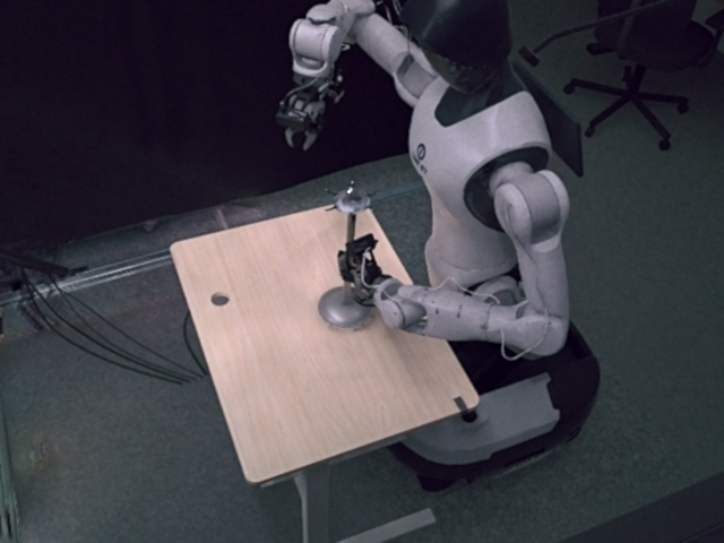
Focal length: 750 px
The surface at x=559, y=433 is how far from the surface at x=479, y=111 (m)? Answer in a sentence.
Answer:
The actual distance between the surface at x=479, y=111 and the surface at x=559, y=433 is close to 1.18 m.
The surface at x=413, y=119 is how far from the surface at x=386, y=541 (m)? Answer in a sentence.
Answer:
The actual distance between the surface at x=386, y=541 and the surface at x=413, y=119 is close to 1.31 m.
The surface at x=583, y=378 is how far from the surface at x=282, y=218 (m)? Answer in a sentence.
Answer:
The actual distance between the surface at x=282, y=218 and the surface at x=583, y=378 is close to 1.05 m.
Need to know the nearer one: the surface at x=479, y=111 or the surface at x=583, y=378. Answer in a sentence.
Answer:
Between the surface at x=583, y=378 and the surface at x=479, y=111, the nearer to the camera turns out to be the surface at x=479, y=111.
